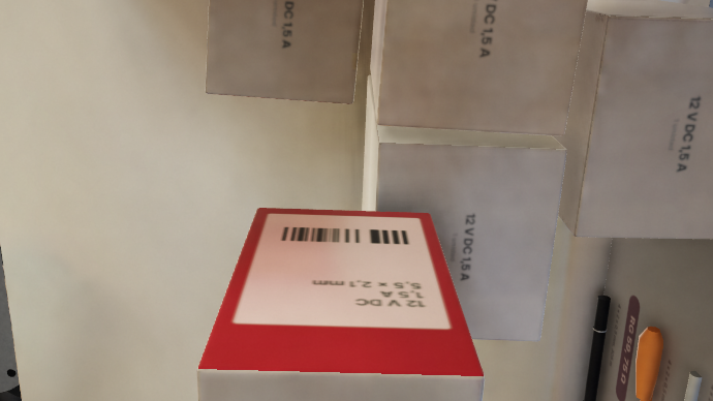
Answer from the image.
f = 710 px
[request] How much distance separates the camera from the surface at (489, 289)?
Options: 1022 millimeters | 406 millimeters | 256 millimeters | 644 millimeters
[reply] 256 millimeters
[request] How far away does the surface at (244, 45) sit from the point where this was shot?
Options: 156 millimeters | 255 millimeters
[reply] 255 millimeters
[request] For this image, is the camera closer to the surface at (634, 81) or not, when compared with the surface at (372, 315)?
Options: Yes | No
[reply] No
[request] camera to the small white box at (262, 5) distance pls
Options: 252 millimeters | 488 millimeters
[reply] 252 millimeters
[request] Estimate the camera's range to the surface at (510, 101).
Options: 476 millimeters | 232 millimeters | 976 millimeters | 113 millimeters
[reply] 232 millimeters
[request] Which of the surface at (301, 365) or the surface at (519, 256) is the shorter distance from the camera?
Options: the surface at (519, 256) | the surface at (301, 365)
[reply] the surface at (301, 365)
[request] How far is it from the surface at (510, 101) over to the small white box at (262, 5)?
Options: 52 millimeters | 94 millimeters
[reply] 94 millimeters
